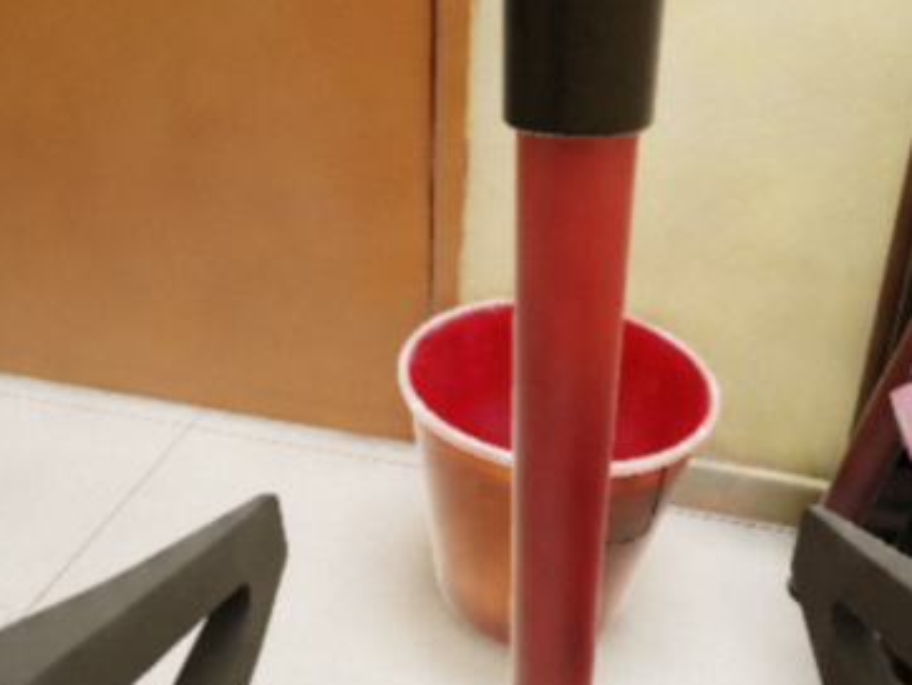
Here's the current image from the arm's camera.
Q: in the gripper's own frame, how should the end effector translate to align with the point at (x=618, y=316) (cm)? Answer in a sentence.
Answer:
The sideways and vertical offset from the gripper's axis to the point at (x=618, y=316) is 1.2 cm to the right and 3.8 cm up.
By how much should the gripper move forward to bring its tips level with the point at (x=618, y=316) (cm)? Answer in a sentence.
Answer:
The gripper's remaining advance to be level with the point at (x=618, y=316) is 0.7 cm.
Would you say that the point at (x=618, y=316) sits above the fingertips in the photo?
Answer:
Yes.
